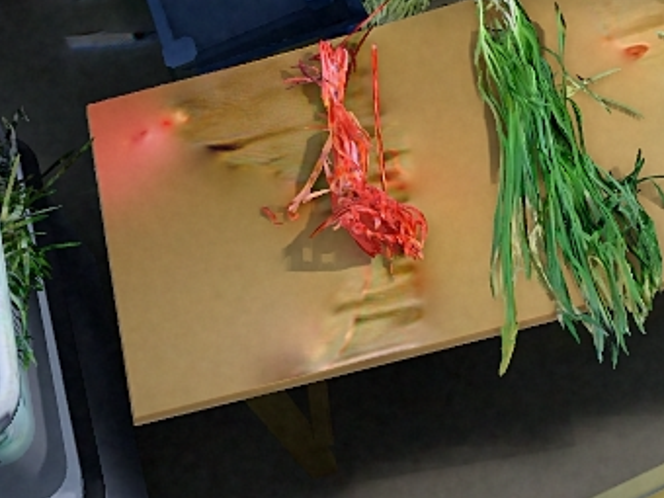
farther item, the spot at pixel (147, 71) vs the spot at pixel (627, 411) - The spot at pixel (147, 71)
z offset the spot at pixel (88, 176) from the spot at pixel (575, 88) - 81 cm
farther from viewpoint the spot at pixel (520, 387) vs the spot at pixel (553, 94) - The spot at pixel (520, 387)
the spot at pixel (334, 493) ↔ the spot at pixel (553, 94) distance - 81 cm
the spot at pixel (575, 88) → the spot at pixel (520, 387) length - 63 cm
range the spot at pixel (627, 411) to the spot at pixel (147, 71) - 112 cm
